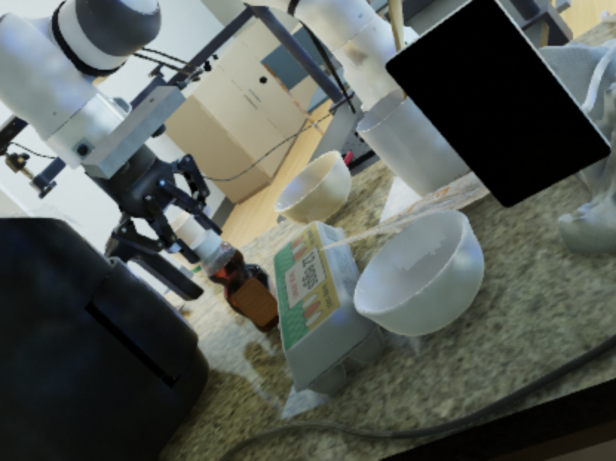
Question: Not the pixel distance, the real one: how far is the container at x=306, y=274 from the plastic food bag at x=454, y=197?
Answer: Around 0.199 m

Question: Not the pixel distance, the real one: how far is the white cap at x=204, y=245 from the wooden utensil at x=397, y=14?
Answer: Around 0.358 m

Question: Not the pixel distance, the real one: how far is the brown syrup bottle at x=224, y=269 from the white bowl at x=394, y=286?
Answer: Around 0.261 m

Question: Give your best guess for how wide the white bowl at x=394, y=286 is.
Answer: Around 0.116 m

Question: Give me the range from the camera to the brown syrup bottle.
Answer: Around 0.918 m

